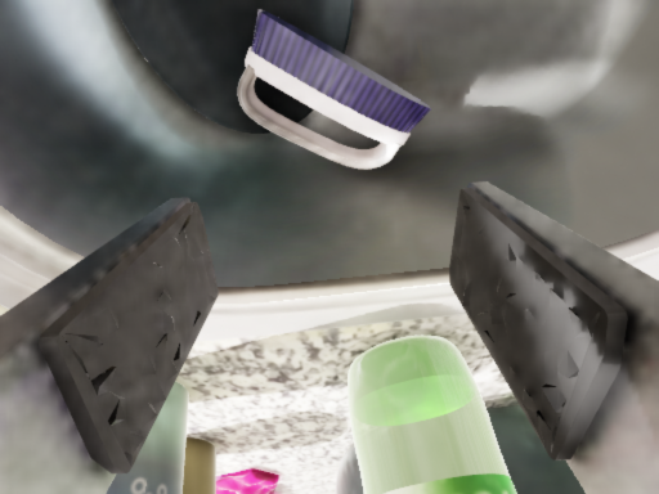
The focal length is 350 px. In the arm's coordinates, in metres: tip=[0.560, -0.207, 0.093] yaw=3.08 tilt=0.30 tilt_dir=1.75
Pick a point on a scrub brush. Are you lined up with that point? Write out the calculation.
Scrub brush: at (285, 54)
Where the gripper would land: (302, 47)
Error right in the image ≈ -0.012 m
Error up in the image ≈ -0.005 m
Image right, in the arm's axes = (cos(yaw), sin(yaw)) = (cos(3.08), sin(3.08)) = (-0.998, 0.062)
Image up, in the arm's axes = (-sin(yaw), cos(yaw)) = (-0.062, -0.998)
Move = error right × image right + error up × image up = -0.012 × (-0.998, 0.062) + (-0.005) × (-0.062, -0.998) = (0.012, 0.004) m
Goal = tip + move = (0.560, -0.207) + (0.012, 0.004) = (0.572, -0.203) m
Distance to move = √(0.012² + 0.004²) = 0.013 m
Lined up (within 0.02 m)? 0.013 < 0.02, so yes
